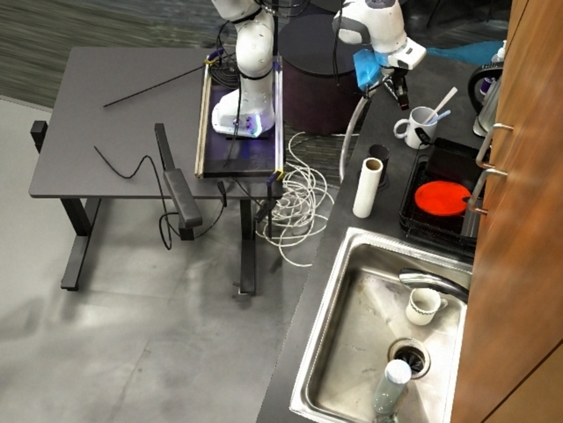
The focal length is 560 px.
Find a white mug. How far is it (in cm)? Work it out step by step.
Position in the image: (420, 307)
Endpoints: (411, 293), (433, 315)
Span in pixels = √((433 − 411)² + (315 − 293)²) = 31 px
Physical span ≈ 8.1 cm
Distance = focal length × physical span / span in pixels = 560 × 8.1 / 31 = 146.3 cm
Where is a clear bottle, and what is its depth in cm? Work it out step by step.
Position in the image: (381, 397)
Endpoints: (375, 389), (396, 401)
Span in pixels = √((396 − 375)² + (401 − 389)²) = 24 px
Physical span ≈ 5.5 cm
Distance = focal length × physical span / span in pixels = 560 × 5.5 / 24 = 128.3 cm
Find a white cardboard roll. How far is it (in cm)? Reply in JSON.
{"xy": [369, 185], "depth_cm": 151.2}
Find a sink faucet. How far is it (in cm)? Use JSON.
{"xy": [408, 281], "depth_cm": 129.2}
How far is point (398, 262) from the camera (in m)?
1.598
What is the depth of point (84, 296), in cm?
242.3
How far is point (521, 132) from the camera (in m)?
0.850
